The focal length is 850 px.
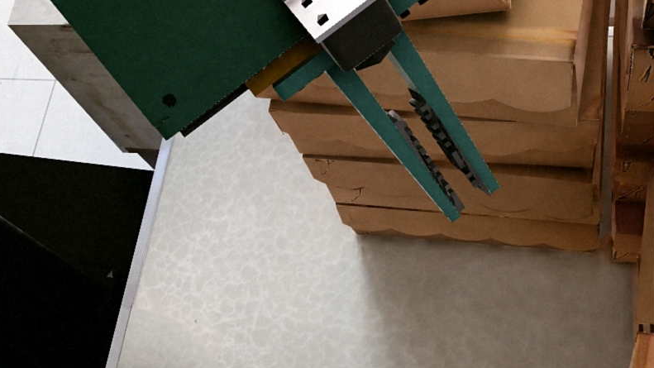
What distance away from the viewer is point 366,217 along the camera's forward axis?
0.673m

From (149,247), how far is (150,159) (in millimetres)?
492

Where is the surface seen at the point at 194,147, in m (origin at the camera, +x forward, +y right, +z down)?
(0.801, -0.124, -0.034)

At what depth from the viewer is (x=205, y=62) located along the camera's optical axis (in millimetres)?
289

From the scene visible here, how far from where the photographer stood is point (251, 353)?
0.707 meters

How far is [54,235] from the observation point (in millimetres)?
1133

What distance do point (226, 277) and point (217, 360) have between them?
7.2 centimetres

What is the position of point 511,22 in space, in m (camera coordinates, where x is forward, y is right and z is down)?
(0.434, 0.095, -0.083)

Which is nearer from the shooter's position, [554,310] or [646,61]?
[646,61]

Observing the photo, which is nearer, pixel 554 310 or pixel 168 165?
pixel 554 310

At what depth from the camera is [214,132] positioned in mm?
803

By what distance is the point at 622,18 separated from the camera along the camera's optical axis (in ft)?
1.735

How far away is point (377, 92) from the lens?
1.555 feet

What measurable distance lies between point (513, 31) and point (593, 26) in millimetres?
103

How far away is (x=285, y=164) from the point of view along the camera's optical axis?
0.774m

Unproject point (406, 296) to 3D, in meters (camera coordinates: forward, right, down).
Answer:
(0.699, 0.066, 0.093)

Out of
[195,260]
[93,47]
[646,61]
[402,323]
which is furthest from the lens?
[195,260]

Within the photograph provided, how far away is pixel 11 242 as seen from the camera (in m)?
0.886

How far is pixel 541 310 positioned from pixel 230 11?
1.513ft

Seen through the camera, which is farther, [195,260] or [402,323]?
[195,260]

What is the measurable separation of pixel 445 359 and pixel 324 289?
118 mm

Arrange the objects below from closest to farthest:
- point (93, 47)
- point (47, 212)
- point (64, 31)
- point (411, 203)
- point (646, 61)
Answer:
1. point (93, 47)
2. point (646, 61)
3. point (411, 203)
4. point (64, 31)
5. point (47, 212)

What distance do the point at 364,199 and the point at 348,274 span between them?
95mm
